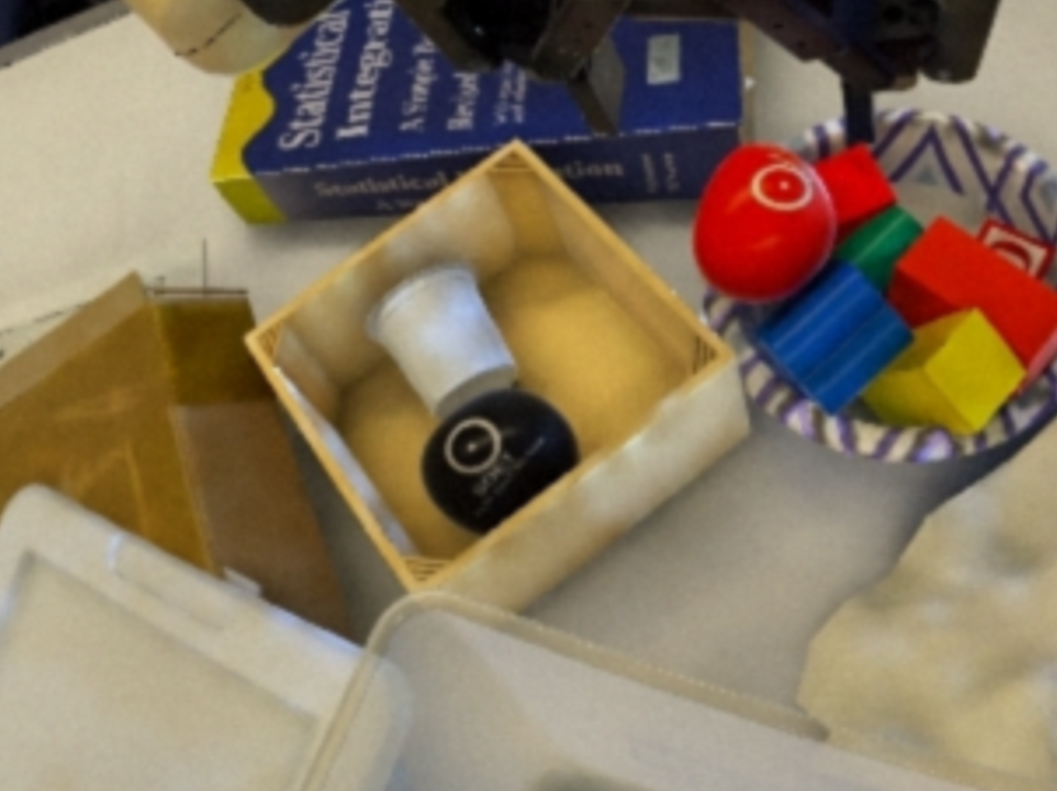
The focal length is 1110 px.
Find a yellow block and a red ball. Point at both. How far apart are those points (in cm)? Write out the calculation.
Yellow block: at (950, 365), depth ≈ 33.9 cm
Red ball: at (750, 253), depth ≈ 36.5 cm
Offset in the image plane ≈ 7.1 cm
Depth offset = 36.5 - 33.9 = 2.6 cm
Total distance = √(offset in the image plane² + depth offset²) = √(7.1² + 2.6²) = 7.6 cm
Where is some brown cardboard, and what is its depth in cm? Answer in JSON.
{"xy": [148, 390], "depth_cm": 40.7}
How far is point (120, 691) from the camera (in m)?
0.350
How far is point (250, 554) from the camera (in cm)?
36.9
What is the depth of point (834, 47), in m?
0.239
